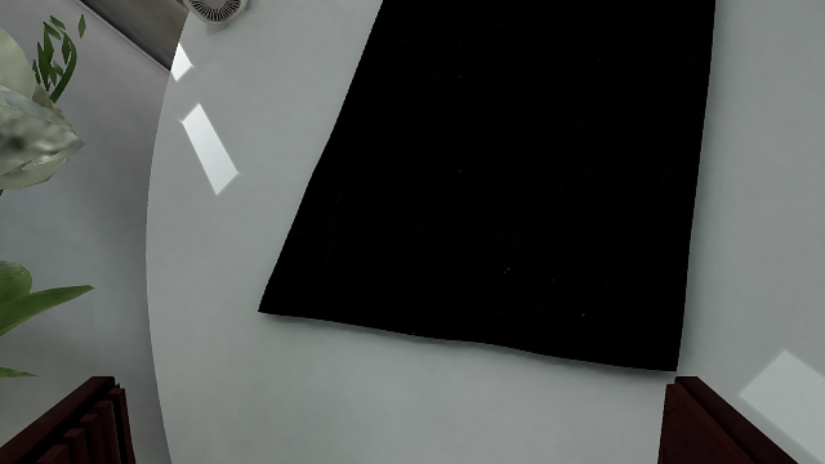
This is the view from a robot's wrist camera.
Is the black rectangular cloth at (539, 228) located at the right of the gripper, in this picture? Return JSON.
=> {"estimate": true}
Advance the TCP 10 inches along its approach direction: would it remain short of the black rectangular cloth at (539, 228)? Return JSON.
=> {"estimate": false}
